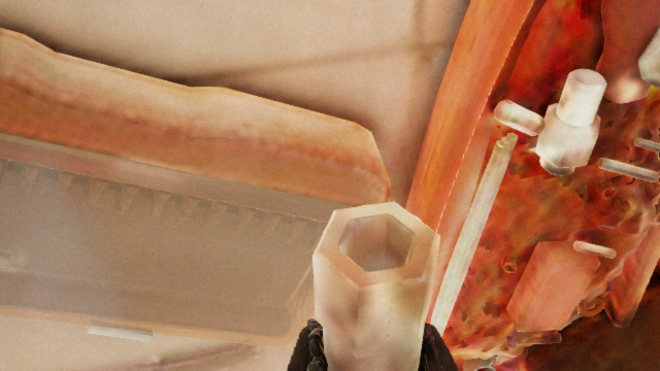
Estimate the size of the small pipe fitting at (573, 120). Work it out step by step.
Real size ≈ 3.6 cm
Edges: (555, 175), (590, 70)
Size in the image = √((590 − 555)² + (175 − 70)²) = 111 px
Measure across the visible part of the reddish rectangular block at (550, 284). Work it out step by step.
Real size ≈ 2.4 cm
Edges: (524, 270), (578, 300)
Size in the image = √((578 − 524)² + (300 − 270)²) = 62 px
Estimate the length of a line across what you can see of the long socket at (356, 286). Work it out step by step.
Real size ≈ 1.7 cm
Edges: (313, 286), (432, 286)
Size in the image = 432 − 313 = 119 px
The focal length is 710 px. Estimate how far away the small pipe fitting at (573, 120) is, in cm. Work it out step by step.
Distance from the camera = focal length × real size ÷ size in the image = 710 × 3.6 ÷ 111 = 23.0 cm
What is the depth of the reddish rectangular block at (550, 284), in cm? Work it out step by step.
Distance from the camera = focal length × real size ÷ size in the image = 710 × 2.4 ÷ 62 = 27.5 cm
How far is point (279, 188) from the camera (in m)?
0.22
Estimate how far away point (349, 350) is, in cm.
10.2
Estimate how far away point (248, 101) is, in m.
0.22
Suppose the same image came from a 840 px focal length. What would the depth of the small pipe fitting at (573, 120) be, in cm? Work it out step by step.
Distance from the camera = focal length × real size ÷ size in the image = 840 × 3.6 ÷ 111 = 27.2 cm
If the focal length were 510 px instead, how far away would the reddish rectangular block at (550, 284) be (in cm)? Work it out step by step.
Distance from the camera = focal length × real size ÷ size in the image = 510 × 2.4 ÷ 62 = 19.7 cm
